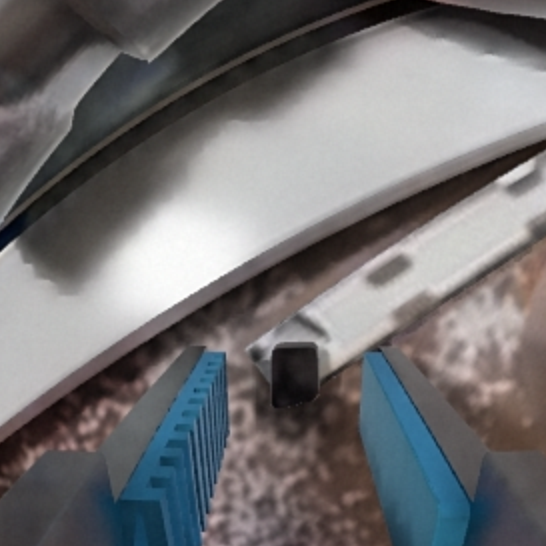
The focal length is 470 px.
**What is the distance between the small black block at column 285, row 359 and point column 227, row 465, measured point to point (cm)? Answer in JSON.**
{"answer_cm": 3.3}

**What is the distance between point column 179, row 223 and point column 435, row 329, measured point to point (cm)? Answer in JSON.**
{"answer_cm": 5.8}

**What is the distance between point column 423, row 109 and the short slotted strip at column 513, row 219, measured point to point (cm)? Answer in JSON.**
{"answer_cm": 3.1}

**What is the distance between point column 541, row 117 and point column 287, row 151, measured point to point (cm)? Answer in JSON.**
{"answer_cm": 4.9}

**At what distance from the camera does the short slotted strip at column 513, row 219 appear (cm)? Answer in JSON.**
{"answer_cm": 9.2}

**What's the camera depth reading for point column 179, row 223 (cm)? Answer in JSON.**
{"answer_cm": 8.9}

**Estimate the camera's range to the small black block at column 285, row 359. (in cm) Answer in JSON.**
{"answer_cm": 9.3}

